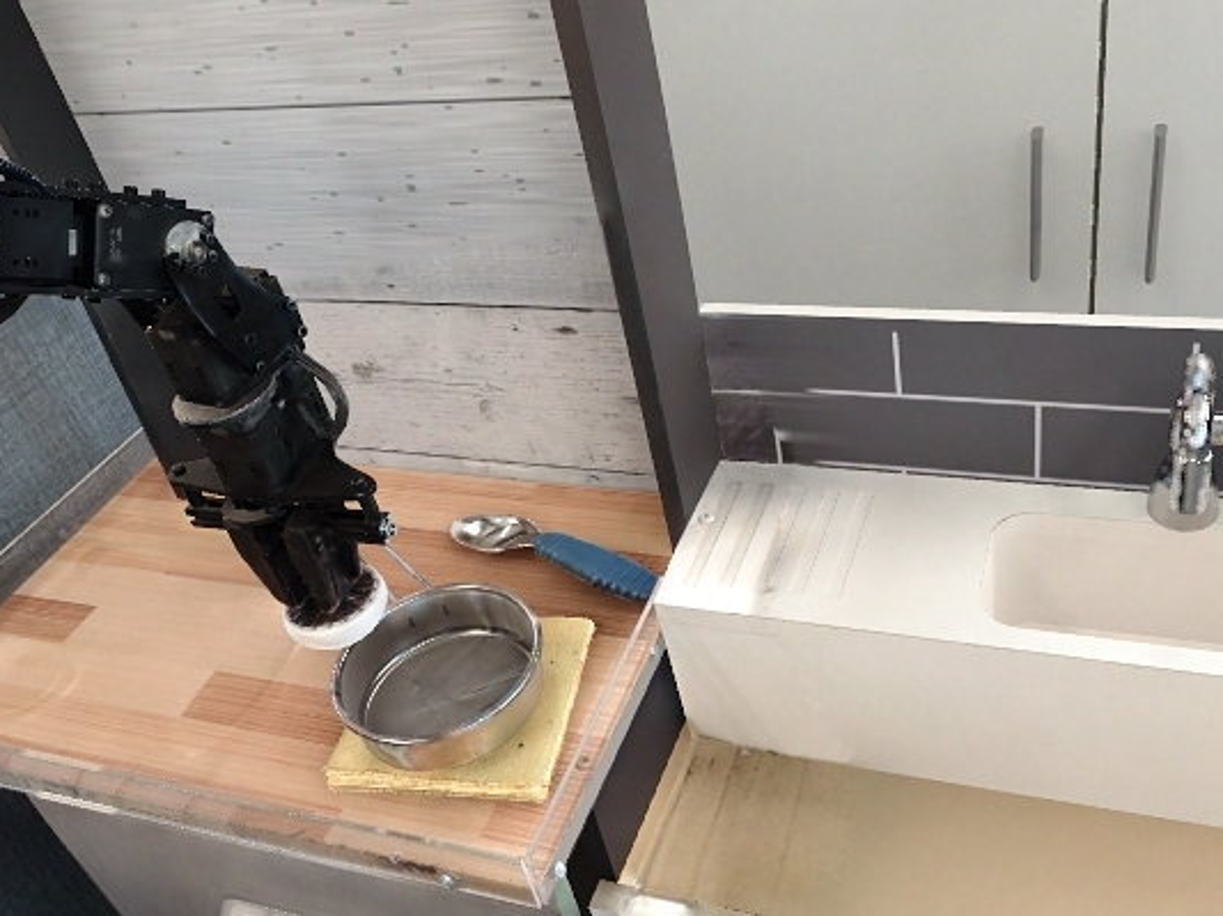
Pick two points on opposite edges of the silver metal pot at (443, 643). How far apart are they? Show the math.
Real size: about 9.6 cm
Edges: (400, 768), (479, 583)
Apparent size = sqrt((479 - 400)^2 + (768 - 583)^2) = 201 px
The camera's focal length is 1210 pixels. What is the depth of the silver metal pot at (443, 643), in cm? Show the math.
Depth = focal length * real size / apparent size = 1210 * 9.6 / 201 = 57.8 cm
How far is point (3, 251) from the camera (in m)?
0.367
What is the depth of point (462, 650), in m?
0.588
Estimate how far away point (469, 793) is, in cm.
52.5
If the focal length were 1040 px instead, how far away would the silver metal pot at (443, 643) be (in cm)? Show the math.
Depth = focal length * real size / apparent size = 1040 * 9.6 / 201 = 49.7 cm
